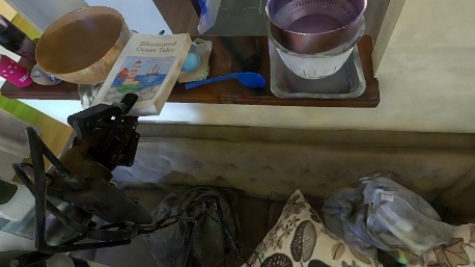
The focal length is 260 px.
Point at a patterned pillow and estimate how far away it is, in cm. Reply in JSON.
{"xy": [288, 258], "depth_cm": 92.6}
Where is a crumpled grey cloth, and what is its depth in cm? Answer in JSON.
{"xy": [399, 221], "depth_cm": 97.3}
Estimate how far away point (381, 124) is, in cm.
103.9
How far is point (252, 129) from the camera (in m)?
1.153
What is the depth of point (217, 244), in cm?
107.8
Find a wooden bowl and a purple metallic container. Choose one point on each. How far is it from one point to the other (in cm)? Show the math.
Wooden bowl: at (91, 46), depth ≈ 90.3 cm
Purple metallic container: at (316, 10), depth ≈ 74.5 cm
Gap in the image plane ≈ 76.6 cm
Depth gap = 90.3 - 74.5 = 15.8 cm
Distance = √(gap in the image plane² + depth gap²) = √(76.6² + 15.8²) = 78.2 cm
